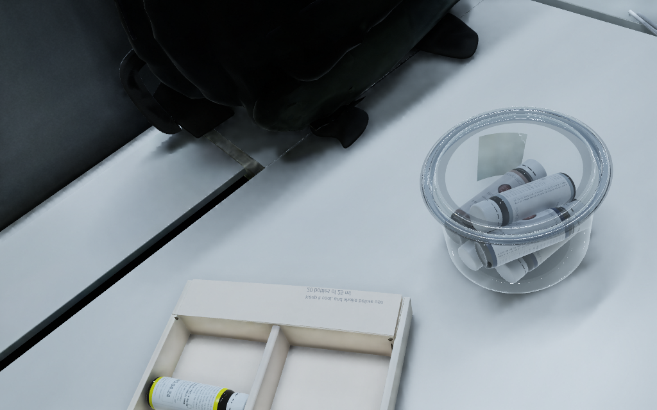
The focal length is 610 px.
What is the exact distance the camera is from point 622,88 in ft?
1.776

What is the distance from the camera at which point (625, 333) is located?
39.7 cm

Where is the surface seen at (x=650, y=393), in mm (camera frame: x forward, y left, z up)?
(368, -196, -115)

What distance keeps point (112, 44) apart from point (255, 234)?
26.5cm

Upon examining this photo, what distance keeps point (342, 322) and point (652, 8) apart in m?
0.453

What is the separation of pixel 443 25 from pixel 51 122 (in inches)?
16.76

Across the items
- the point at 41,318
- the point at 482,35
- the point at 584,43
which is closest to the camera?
the point at 41,318

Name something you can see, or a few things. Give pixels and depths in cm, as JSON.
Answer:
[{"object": "clear round tub", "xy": [555, 257], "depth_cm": 40.2}]

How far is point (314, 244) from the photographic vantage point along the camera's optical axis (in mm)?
517

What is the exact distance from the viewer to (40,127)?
624 millimetres

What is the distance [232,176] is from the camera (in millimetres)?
606

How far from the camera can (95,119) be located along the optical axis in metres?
0.657

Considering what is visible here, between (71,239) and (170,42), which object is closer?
(170,42)

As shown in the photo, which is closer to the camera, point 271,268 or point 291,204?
point 271,268

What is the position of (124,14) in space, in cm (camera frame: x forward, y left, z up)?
(53.9, 18.1, 16.9)

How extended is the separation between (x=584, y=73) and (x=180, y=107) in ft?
1.318

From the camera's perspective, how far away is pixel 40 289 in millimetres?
570

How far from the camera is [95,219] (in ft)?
2.021
